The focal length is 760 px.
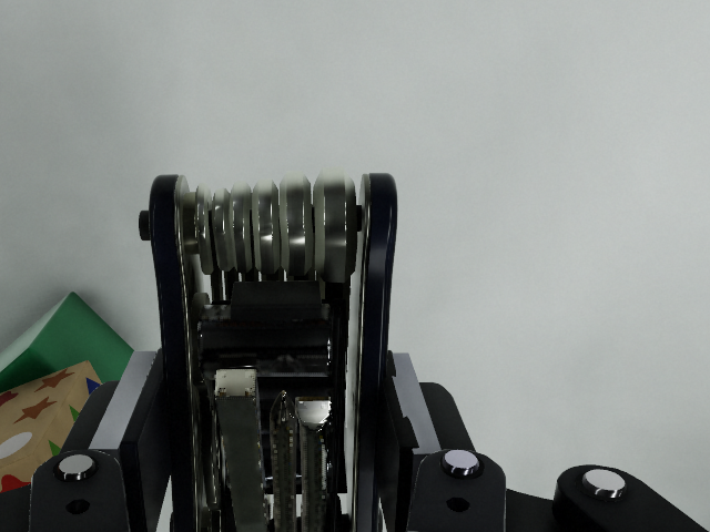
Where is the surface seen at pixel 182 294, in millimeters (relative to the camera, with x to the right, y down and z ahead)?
(-30, 5, 129)

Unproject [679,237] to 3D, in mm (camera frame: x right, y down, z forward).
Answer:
(113, -9, 279)

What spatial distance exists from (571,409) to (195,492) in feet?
0.629

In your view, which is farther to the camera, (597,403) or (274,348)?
(597,403)

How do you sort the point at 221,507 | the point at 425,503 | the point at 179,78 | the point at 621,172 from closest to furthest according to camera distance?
the point at 425,503
the point at 221,507
the point at 179,78
the point at 621,172

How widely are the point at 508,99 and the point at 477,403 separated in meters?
0.114

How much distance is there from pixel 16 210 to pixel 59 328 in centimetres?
4.8

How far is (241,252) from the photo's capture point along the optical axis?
0.130 m

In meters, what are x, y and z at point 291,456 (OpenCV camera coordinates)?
(-0.011, 0.033, 0.131)

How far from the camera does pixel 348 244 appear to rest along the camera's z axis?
0.128 metres

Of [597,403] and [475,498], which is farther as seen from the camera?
[597,403]

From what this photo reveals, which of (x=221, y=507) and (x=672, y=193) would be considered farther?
(x=672, y=193)

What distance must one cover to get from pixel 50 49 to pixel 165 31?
3.8 cm

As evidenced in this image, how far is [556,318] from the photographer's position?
0.286m

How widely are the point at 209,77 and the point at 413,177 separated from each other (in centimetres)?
7.6

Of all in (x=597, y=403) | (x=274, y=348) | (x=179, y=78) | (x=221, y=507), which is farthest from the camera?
(x=597, y=403)

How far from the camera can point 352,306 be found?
0.503 ft

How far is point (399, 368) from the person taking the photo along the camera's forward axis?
0.467 ft

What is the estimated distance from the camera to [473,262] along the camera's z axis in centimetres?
27.6

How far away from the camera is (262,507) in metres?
0.141

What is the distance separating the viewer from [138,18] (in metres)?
0.240

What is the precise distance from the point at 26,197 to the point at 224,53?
3.35 inches

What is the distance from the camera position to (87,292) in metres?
0.269
